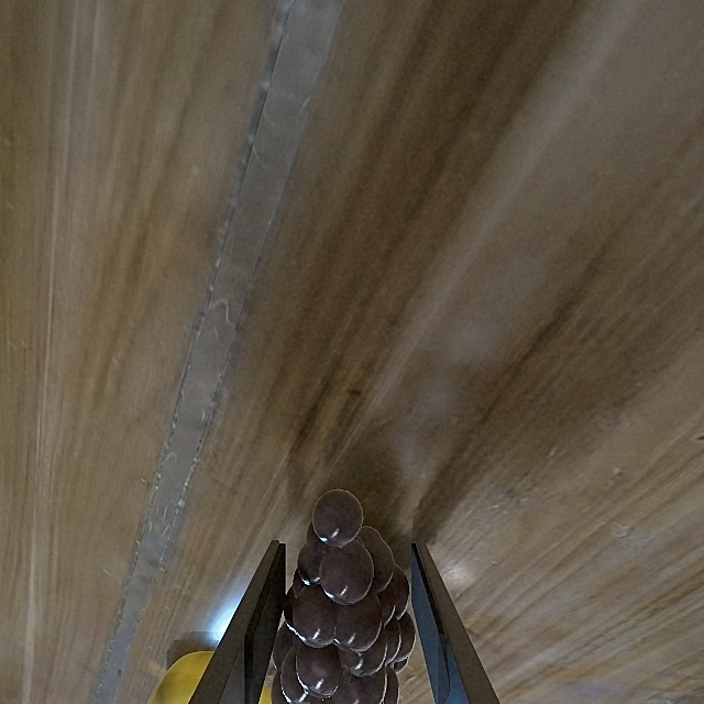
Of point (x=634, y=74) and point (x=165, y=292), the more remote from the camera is point (x=165, y=292).
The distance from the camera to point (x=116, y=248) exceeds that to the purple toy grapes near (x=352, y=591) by 3.6 centimeters.
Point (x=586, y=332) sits 11.7 centimeters from the camera.
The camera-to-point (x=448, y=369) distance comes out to 13.4 centimeters.
